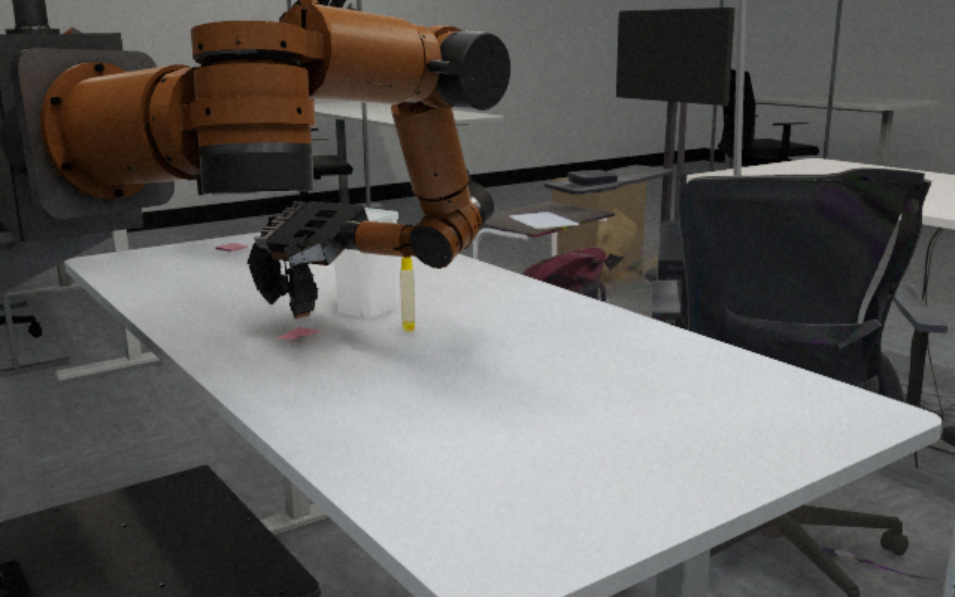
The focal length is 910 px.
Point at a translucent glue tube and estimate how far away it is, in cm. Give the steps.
Pixel: (409, 296)
Edge pixels: (407, 270), (407, 330)
Size in the image = 330 - 270 = 60 px
True size ≈ 10.7 cm
Depth = focal length * true size / size in the image = 910 * 10.7 / 60 = 162.3 cm
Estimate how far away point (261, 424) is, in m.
1.205
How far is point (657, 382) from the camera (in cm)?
133.2
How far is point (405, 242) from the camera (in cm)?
138.0
